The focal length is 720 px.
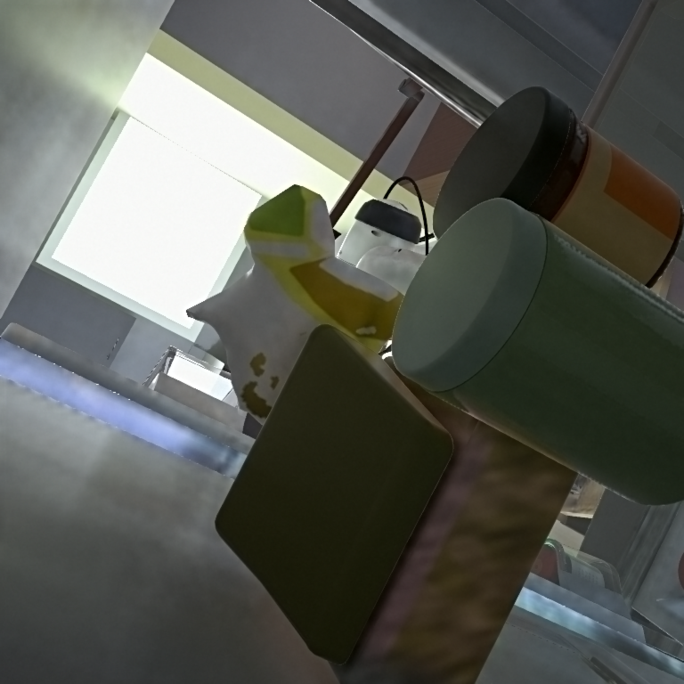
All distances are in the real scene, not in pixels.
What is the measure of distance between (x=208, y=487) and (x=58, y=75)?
1.029 feet

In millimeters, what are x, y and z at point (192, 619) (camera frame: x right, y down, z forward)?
(-59, 110, 283)

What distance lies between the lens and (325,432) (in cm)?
31.9

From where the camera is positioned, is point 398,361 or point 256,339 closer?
point 398,361

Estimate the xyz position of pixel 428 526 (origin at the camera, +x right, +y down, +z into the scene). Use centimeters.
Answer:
(3.3, 7.0, 27.1)

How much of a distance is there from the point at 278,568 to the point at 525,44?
511 millimetres

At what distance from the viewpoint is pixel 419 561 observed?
0.27 meters

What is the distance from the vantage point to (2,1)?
0.19 metres

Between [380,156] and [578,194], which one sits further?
[380,156]

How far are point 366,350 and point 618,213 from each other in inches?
5.26

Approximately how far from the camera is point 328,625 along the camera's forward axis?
10.57 inches

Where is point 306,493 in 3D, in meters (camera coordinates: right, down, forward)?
(-0.015, 0.066, 0.310)

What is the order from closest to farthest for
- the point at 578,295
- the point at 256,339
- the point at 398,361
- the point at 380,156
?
the point at 578,295, the point at 398,361, the point at 256,339, the point at 380,156

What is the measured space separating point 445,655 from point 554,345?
144mm

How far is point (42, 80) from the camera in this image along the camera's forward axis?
280mm

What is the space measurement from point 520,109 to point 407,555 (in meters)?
0.19

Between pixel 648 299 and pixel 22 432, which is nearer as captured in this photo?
pixel 648 299

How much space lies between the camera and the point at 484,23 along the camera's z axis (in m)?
0.61

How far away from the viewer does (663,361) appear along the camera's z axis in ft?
0.70

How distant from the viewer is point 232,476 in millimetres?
635

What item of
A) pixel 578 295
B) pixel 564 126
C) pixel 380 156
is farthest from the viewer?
pixel 380 156

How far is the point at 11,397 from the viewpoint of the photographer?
490 mm

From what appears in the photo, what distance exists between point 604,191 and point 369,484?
0.15 metres
